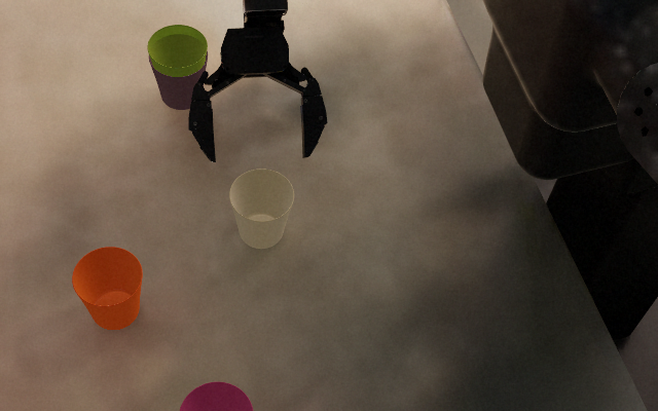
- What's the range from the camera to the orange plastic cup located at <112, 275>, in metres?
- The orange plastic cup located at <112, 275> sits about 1.187m away.
- Please report the distance between the lens and the surface at <517, 109>. Use metres.
- Estimated at 1.083m.
- The green plastic cup located at <191, 46> or the surface at <568, 165>, farther from camera?
- It would be the green plastic cup located at <191, 46>.
- Work out how far the pale yellow plastic cup located at <258, 218> is from the camera's viewpoint. Use metres.
- That's 1.281m.
- I want to know how far the surface at <652, 24> is from the camera. Use metres.
- The surface at <652, 24> sits about 0.819m away.
